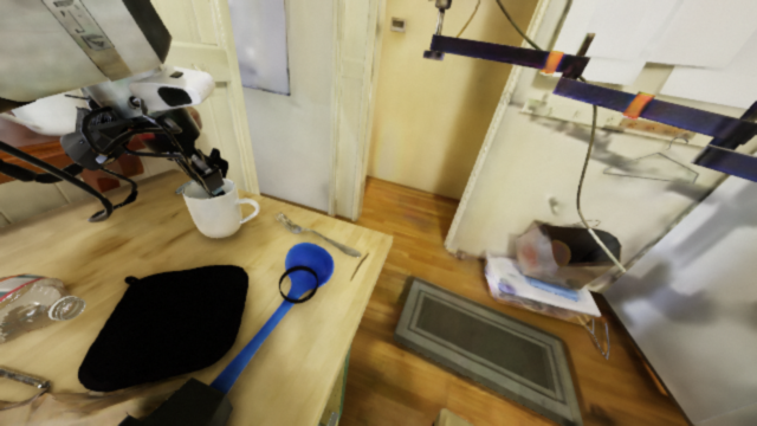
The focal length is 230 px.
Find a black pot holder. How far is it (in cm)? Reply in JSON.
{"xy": [138, 337], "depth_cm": 29.2}
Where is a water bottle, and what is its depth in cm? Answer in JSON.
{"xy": [23, 299], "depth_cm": 27.1}
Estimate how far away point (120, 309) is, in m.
0.317
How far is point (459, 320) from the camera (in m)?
1.420
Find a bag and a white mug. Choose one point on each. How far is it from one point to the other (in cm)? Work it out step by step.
Bag: pixel (573, 247), depth ≈ 155.9 cm
White mug: pixel (219, 221), depth ≈ 43.1 cm
Difference across the image ≈ 161.9 cm
Depth difference = 155.9 - 43.1 = 112.8 cm
Distance = √(difference across the image² + depth difference²) = √(161.9² + 112.8²) = 197.3 cm
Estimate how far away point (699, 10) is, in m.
0.962
